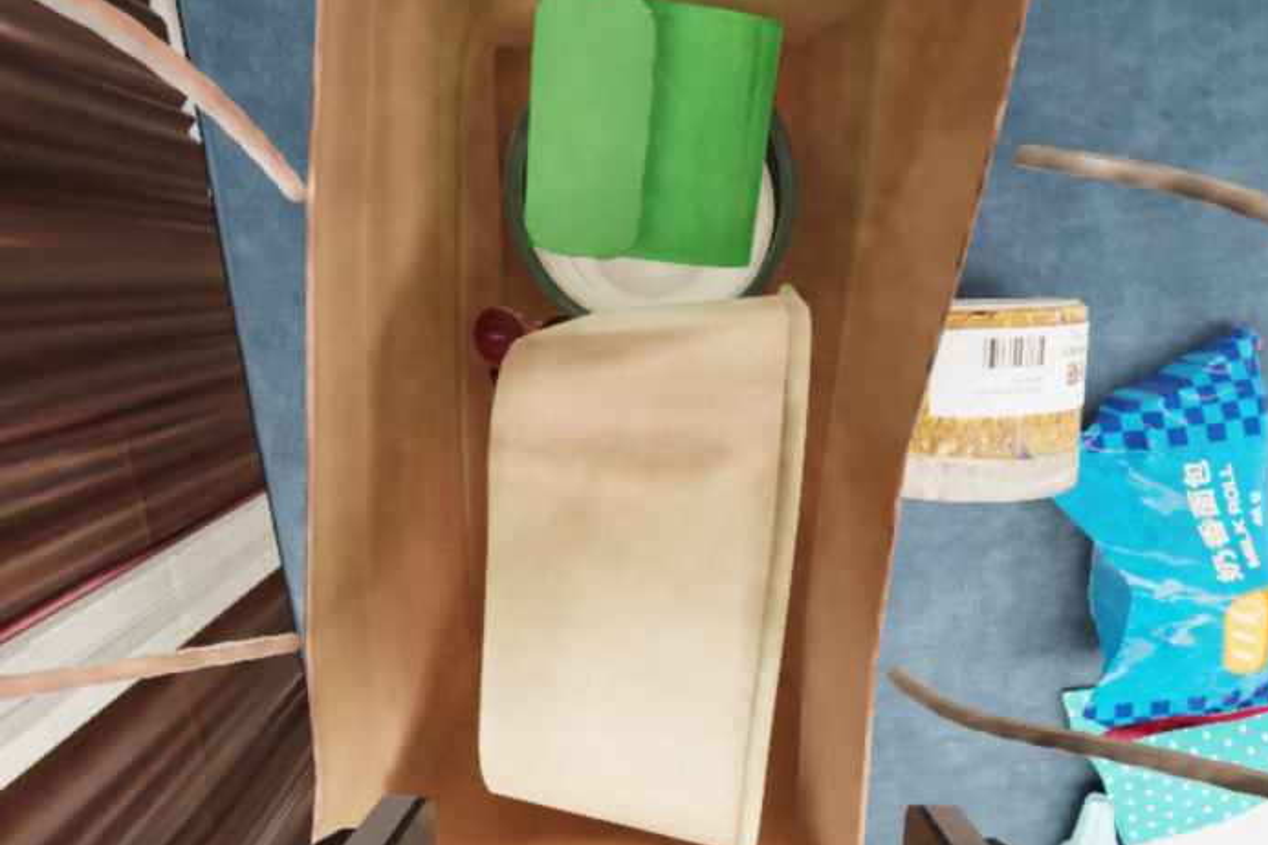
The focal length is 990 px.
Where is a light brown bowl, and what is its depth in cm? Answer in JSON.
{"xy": [677, 662], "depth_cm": 18.0}
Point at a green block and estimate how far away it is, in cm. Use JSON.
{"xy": [662, 120], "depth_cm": 25.7}
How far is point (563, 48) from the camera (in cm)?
23.3
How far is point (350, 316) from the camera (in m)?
0.177
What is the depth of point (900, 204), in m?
0.198
